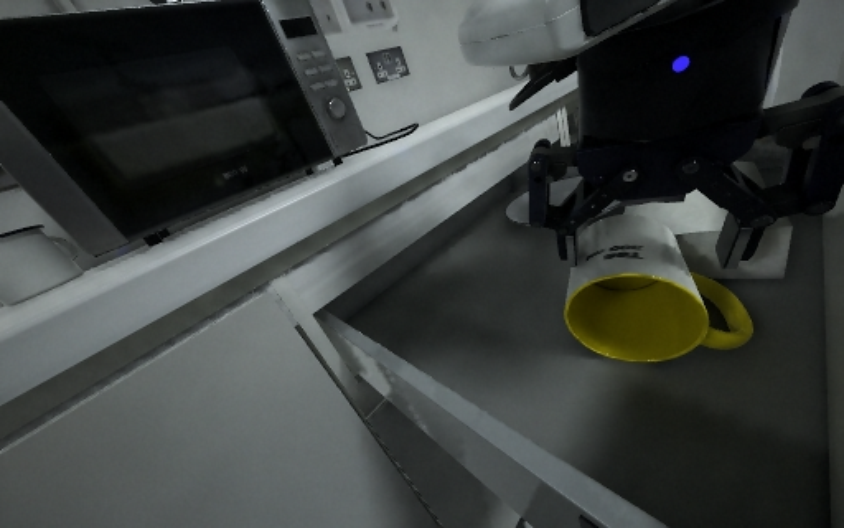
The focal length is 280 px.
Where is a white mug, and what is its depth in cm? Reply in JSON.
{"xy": [630, 282], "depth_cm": 26.8}
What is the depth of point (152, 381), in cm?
19.7
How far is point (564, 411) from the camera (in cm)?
20.3
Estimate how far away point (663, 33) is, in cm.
10.6
